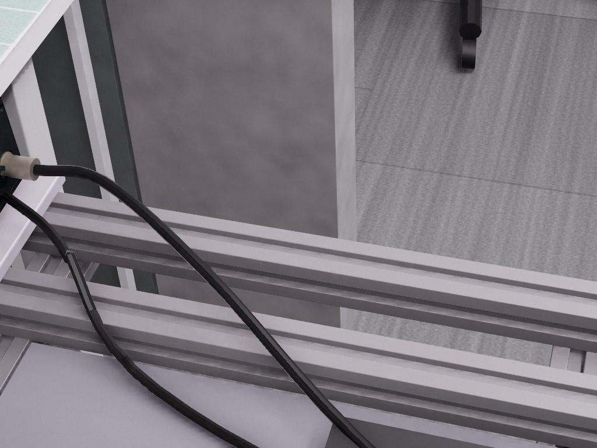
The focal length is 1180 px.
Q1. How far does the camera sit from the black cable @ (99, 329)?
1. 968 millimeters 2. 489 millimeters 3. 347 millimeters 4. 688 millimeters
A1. 4

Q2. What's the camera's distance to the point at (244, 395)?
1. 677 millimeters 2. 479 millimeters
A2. 1

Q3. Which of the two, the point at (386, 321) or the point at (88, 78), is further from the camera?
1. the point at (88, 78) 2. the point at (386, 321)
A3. 2

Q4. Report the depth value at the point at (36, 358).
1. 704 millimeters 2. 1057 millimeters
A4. 1

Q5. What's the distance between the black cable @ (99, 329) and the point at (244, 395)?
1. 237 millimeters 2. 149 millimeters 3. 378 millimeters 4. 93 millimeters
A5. 4

